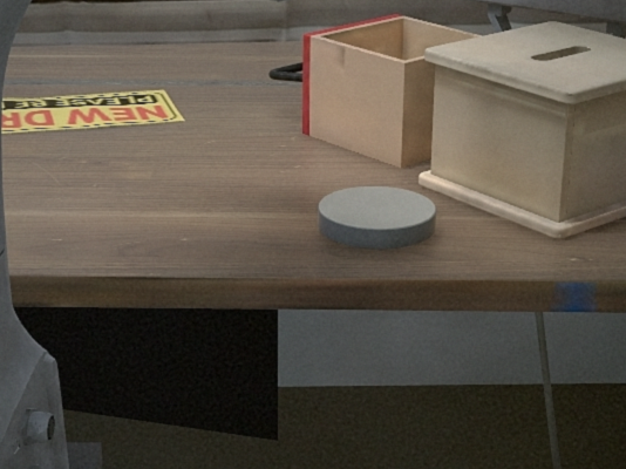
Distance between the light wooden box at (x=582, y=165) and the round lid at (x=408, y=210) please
My estimate is 13 centimeters.

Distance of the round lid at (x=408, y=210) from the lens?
Depth: 106 centimeters.

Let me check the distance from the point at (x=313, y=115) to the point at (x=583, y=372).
The distance is about 156 centimeters.

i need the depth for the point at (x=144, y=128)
129 centimeters, roughly.

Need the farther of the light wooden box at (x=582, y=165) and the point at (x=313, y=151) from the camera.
That would be the point at (x=313, y=151).

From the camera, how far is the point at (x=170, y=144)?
Close to 124 centimeters.

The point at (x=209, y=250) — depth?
Close to 103 centimeters.

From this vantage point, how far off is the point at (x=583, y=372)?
269 centimeters.

